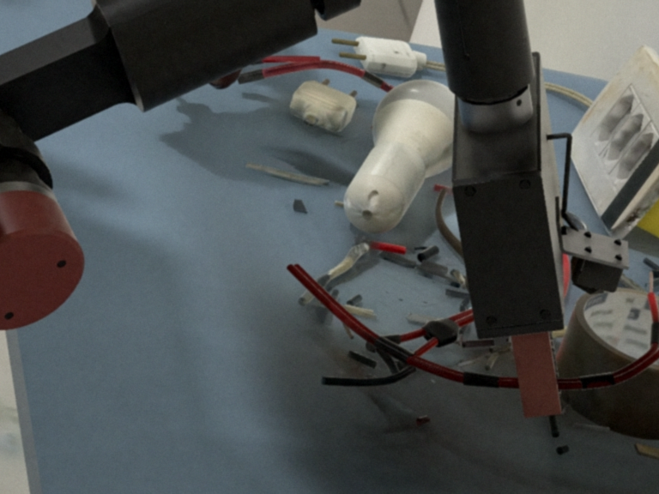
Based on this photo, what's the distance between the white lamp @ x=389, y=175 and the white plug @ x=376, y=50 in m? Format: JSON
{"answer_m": 0.22}
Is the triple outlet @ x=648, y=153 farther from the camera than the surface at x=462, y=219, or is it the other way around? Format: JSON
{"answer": "triple outlet @ x=648, y=153"}
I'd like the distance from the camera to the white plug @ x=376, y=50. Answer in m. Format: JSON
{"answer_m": 2.18}
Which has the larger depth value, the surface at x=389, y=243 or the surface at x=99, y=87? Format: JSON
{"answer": "surface at x=389, y=243"}
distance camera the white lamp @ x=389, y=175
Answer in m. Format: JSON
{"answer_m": 1.98}
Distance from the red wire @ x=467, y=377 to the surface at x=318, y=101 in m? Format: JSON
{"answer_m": 0.35}
